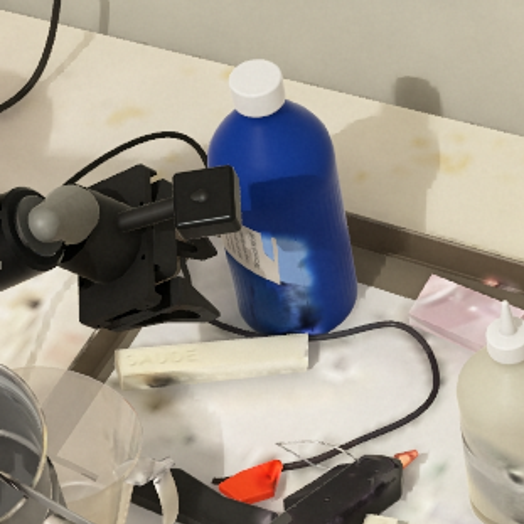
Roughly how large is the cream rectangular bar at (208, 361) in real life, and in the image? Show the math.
True size ≈ 14.3 cm
Edge pixels: (116, 370), (308, 353)
Size in the image = √((308 − 116)² + (370 − 353)²) = 193 px
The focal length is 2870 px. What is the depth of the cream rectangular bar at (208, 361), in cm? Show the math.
Distance = focal length × true size ÷ size in the image = 2870 × 14.3 ÷ 193 = 212.6 cm
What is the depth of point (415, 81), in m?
2.310
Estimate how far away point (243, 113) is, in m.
2.010
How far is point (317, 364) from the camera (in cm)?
213.0
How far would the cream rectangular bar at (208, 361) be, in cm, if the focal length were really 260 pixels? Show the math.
Distance = focal length × true size ÷ size in the image = 260 × 14.3 ÷ 193 = 19.3 cm
